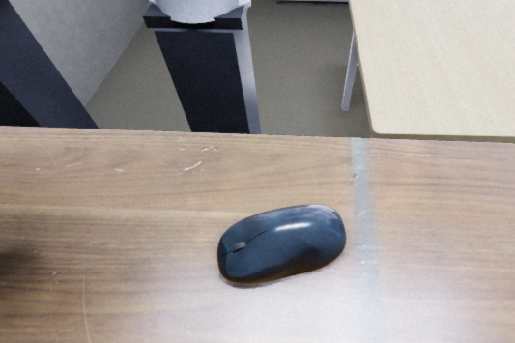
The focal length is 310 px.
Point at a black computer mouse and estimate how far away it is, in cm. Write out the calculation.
Position in the image: (275, 242)
Endpoints: (217, 258), (344, 227)
Size in the image = sqrt((344 - 217)^2 + (258 - 227)^2) = 131 px
Physical size: about 11.8 cm
Distance from the camera = focal length * physical size / size in the image = 310 * 11.8 / 131 = 27.9 cm
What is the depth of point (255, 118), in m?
0.841
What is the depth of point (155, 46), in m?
2.025
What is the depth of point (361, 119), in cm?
161.8
